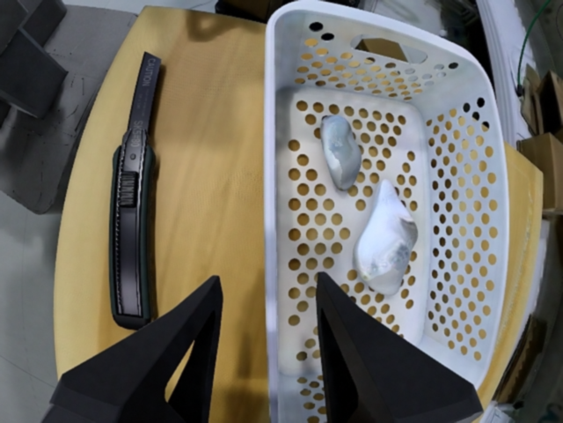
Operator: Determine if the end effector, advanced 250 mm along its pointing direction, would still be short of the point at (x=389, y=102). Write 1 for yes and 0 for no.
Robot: 0
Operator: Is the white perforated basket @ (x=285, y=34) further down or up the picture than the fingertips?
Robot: Up.
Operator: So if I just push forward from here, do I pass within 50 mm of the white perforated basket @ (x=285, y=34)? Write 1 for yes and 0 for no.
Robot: 0
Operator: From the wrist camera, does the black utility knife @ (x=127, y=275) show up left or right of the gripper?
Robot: Left.
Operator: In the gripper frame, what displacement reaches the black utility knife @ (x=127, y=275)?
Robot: 111 mm left / 47 mm down / 50 mm forward.
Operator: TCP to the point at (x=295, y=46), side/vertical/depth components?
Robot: 15 mm right / 102 mm up / 107 mm forward.
